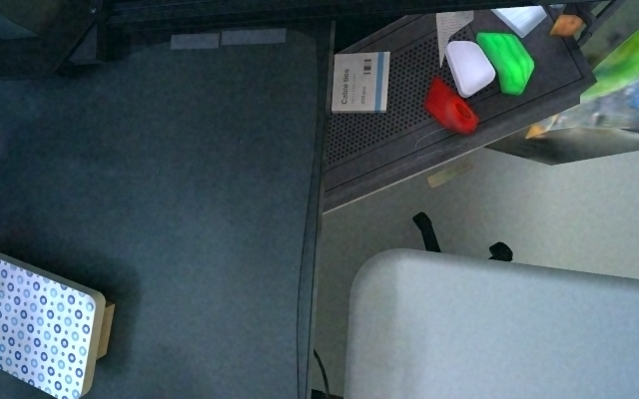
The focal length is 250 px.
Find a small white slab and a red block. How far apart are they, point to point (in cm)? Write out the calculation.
Small white slab: pixel (464, 74), depth: about 32.9 cm
Red block: pixel (436, 103), depth: about 33.9 cm
Difference across the image: about 4.7 cm
Depth difference = 33.9 - 32.9 = 1.0 cm
Distance = sqrt(difference across the image^2 + depth difference^2) = sqrt(4.7^2 + 1.0^2) = 4.8 cm
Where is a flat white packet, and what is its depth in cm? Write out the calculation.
Location: (353, 72)
Opposite edges: (359, 112), (362, 53)
Size in pixels = sqrt((362 - 359)^2 + (112 - 53)^2) = 59 px
Physical size: about 8.4 cm
Depth = focal length * physical size / size in pixels = 250 * 8.4 / 59 = 35.6 cm
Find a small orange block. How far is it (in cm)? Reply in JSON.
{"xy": [563, 29], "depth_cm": 31.1}
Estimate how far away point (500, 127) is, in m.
0.348
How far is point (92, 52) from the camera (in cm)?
25.0
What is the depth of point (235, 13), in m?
0.226
